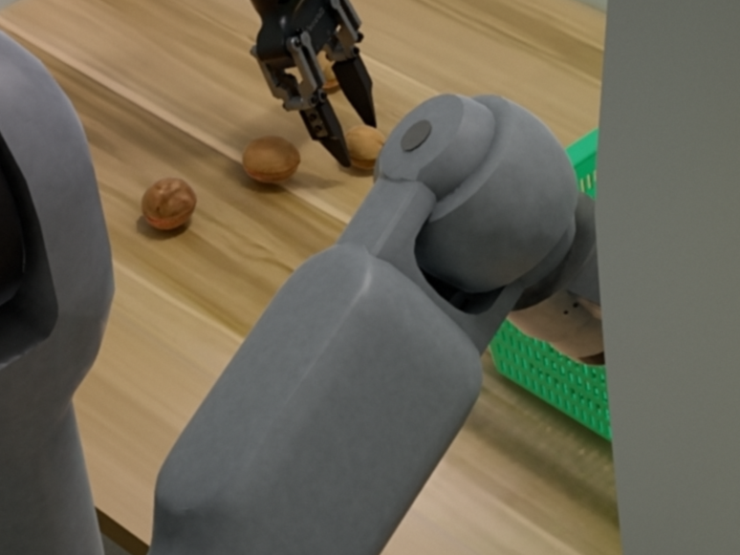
- What's the camera-distance offset of the brown walnut @ (270, 154) beyond point (511, 117)? Report lengths in millimeters.
- 521 mm.
- Tell me how far into the scene point (490, 157) sits, measured from the camera. Report lengths in millimeters.
- 1003 mm.
- How far into the scene is point (292, 106), counting from the camera? Report lengths in millimeters.
- 1503 mm.
- Give an estimate of the distance between point (355, 249) and the brown walnut @ (270, 154). Report lengths in millimeters.
- 550 mm.
- Depth estimate for point (355, 249), please. Report lengths in millimeters.
- 997 mm.
